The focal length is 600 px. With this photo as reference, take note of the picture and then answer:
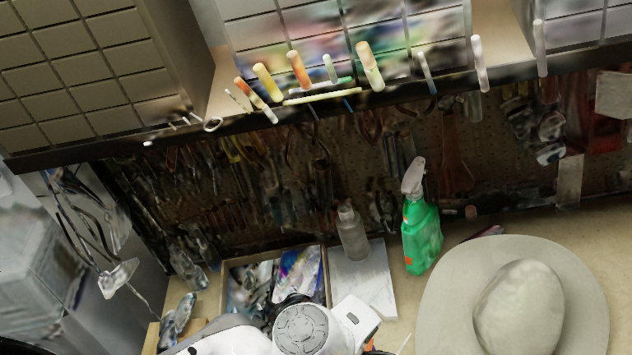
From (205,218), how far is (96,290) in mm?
660

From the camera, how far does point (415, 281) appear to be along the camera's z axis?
4.177ft

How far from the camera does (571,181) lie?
124.3cm

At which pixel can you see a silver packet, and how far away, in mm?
(307, 271), 1315 mm

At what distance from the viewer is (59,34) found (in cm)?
78.5

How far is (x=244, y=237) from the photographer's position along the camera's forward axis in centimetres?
139.6

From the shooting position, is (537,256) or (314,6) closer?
(314,6)

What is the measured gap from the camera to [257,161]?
4.027ft

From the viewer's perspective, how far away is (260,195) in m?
1.246

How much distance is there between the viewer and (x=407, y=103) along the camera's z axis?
1131mm

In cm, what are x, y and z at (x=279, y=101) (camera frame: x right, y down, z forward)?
(-5.1, -10.6, 83.1)

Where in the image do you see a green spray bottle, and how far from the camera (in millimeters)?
[424, 246], 1234 millimeters

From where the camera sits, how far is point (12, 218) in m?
1.678

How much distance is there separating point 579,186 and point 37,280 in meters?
1.326

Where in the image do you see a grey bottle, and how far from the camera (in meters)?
(355,246), 1.280 meters

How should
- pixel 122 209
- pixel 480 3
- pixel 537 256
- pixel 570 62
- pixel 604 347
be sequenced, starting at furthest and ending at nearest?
pixel 122 209 > pixel 537 256 > pixel 604 347 > pixel 480 3 > pixel 570 62

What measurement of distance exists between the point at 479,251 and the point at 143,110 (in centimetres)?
68.3

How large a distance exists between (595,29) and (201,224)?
906 millimetres

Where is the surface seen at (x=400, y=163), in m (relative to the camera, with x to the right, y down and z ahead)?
(0.166, -0.028, 1.178)

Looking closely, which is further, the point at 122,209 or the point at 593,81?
the point at 122,209
